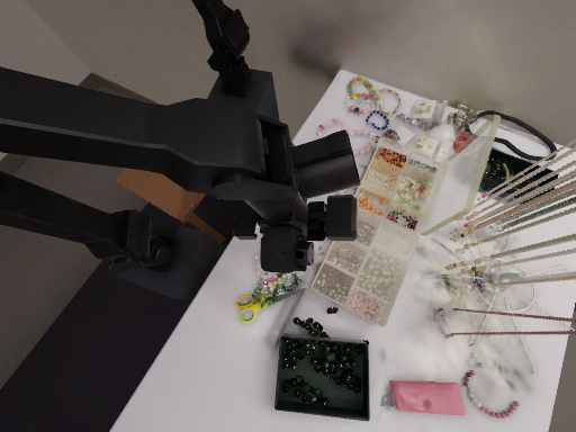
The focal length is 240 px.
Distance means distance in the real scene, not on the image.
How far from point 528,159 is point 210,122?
62.9 cm

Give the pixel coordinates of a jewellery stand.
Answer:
(492, 276)

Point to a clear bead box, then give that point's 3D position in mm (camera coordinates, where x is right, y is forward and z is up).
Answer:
[345,278], at (101, 425, -108)

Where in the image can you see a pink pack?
(417,395)

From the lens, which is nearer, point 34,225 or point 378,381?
point 34,225

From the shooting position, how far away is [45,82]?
0.148 metres

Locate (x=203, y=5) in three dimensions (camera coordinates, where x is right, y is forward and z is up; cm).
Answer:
(-15.6, 45.1, 38.8)

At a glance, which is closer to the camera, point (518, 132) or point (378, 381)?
point (378, 381)

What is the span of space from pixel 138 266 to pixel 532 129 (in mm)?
808

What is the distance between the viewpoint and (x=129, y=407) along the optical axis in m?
0.421

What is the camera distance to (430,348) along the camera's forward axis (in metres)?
0.415

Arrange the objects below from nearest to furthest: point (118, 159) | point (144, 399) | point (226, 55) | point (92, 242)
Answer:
point (118, 159) → point (92, 242) → point (144, 399) → point (226, 55)

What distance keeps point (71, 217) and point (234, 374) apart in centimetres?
34.5

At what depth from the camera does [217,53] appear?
0.512 metres

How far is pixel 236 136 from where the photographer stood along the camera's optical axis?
0.189m

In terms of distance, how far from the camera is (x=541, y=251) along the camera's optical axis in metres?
0.452

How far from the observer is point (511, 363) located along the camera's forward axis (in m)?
0.399

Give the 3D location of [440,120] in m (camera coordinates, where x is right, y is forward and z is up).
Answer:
(0.339, 0.545, 0.212)

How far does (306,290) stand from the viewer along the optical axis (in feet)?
1.515

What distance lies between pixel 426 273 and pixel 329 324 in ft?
0.671
